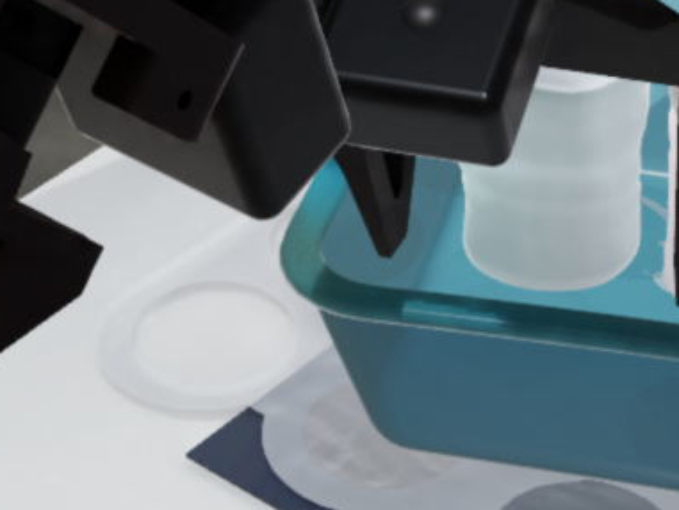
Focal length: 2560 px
Less than 13 cm from the camera: is that where pixel column 127, row 43 is? Return a boolean. -> False
Would you say pixel column 6, row 220 is behind pixel column 421, row 59, depth-wise, from the camera's view? Return a boolean. -> False
Compare the depth of pixel column 36, row 47 and pixel column 310, row 214. Which is farther? -> Pixel column 310, row 214
Find which of pixel column 412, row 125 and pixel column 264, row 38 lies farther from the camera. -> Pixel column 412, row 125
